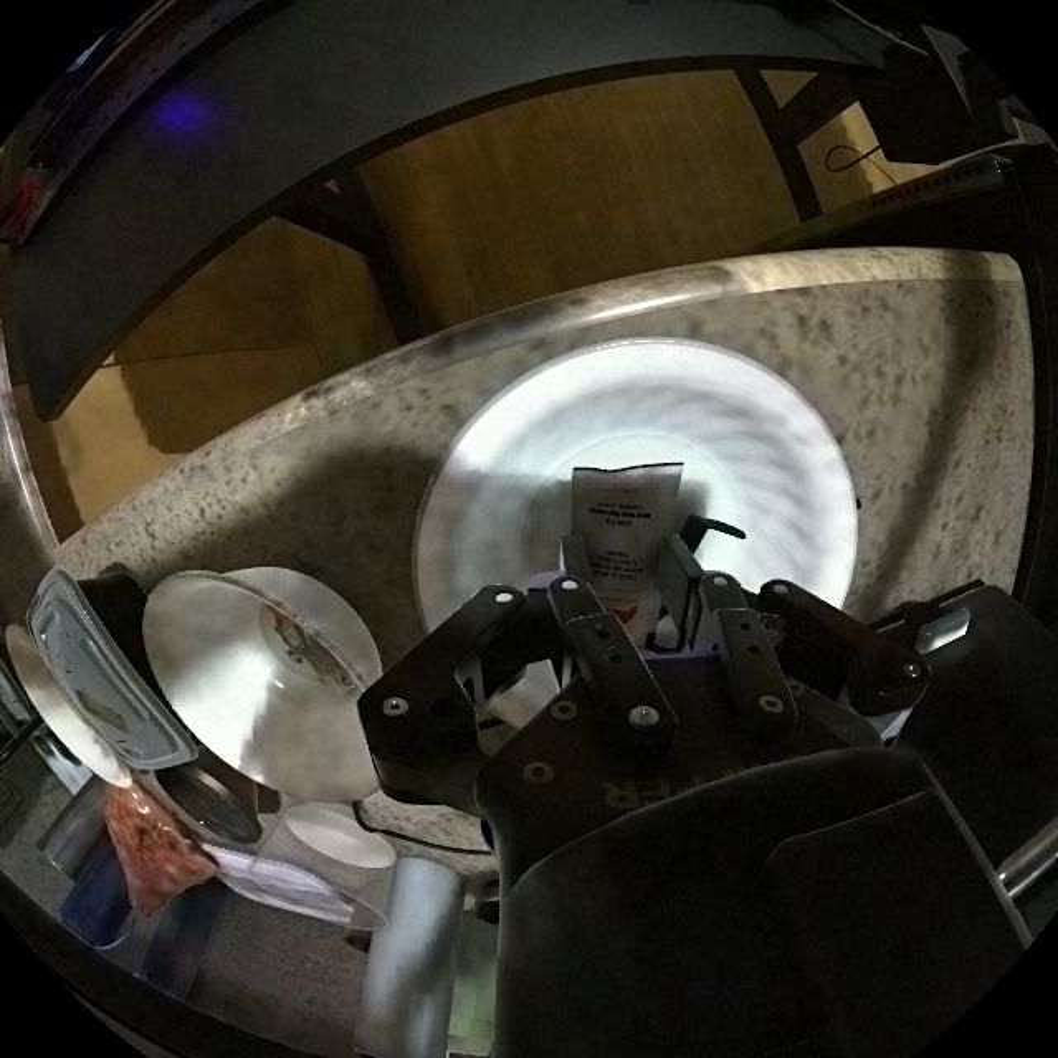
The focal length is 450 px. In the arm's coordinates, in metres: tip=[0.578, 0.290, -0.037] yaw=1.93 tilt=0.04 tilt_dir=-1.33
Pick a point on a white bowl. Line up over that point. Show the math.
White bowl: pixel (235, 668)
Going straight down, the gripper lands at: (609, 533)
Error right in the picture ≈ -0.211 m
Error up in the picture ≈ -0.084 m
Picture right, in the arm's axes = (cos(yaw), sin(yaw)) = (cos(1.93), sin(1.93)) = (-0.352, 0.936)
Picture up, in the arm's axes = (-sin(yaw), cos(yaw)) = (-0.936, -0.352)
Move = error right × picture right + error up × picture up = -0.211 × (-0.352, 0.936) + (-0.084) × (-0.936, -0.352) = (0.153, -0.168) m
Target = tip + move = (0.578, 0.290) + (0.153, -0.168) = (0.731, 0.122) m
Length of the move = √(0.153² + (-0.168)²) = 0.227 m
Lined up to begin with (within 0.02 m)? 0.227 ≥ 0.02, so no
